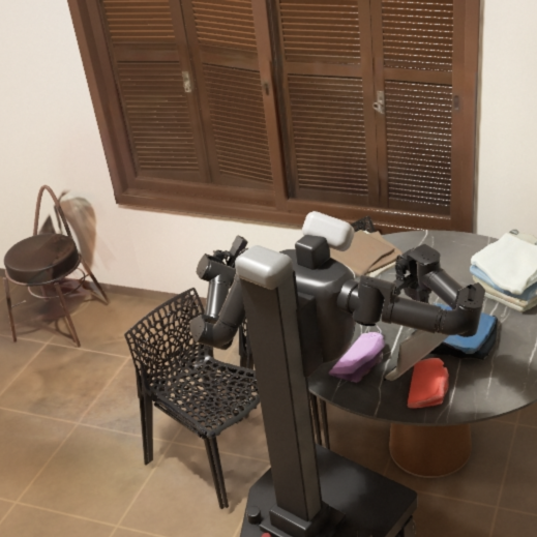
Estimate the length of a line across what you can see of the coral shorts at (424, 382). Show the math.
Real size ≈ 13.8 cm
Edges: (410, 382), (449, 382)
Size in pixels = 449 − 410 = 39 px
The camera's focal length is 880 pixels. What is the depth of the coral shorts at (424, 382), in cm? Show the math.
Distance from the camera = focal length × real size / size in pixels = 880 × 13.8 / 39 = 311.4 cm
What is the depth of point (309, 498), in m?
3.12
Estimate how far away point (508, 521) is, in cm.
362.2
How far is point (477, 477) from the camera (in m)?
3.83
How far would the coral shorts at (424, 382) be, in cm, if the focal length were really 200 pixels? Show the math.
Distance from the camera = focal length × real size / size in pixels = 200 × 13.8 / 39 = 70.8 cm
